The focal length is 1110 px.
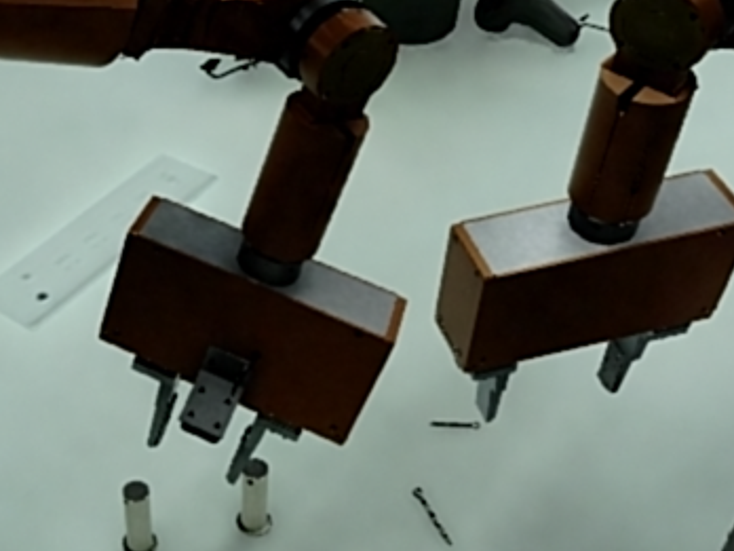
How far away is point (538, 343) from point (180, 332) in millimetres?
206

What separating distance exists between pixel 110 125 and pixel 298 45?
764mm

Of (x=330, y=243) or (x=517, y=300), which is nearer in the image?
(x=517, y=300)

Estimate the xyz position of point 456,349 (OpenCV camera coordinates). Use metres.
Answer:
(0.049, 0.043, 0.680)

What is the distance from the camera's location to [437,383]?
99.8 centimetres

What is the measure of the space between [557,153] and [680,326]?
574 millimetres

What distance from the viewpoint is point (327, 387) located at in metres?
0.633

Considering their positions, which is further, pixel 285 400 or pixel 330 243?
pixel 330 243

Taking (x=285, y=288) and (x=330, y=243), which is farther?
(x=330, y=243)

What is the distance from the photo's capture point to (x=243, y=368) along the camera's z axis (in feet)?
2.082

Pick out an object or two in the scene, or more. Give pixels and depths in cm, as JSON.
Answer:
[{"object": "dark grey handheld gadget", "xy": [526, 7], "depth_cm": 144.4}]

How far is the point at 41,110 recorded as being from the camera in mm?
1273

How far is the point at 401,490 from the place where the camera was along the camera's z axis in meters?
0.906

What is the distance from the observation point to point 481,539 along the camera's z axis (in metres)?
0.880

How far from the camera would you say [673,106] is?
56.8 cm

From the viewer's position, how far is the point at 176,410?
943mm

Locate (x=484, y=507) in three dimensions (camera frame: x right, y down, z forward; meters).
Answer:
(0.084, 0.177, 0.903)

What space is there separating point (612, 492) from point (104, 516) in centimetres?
39.2
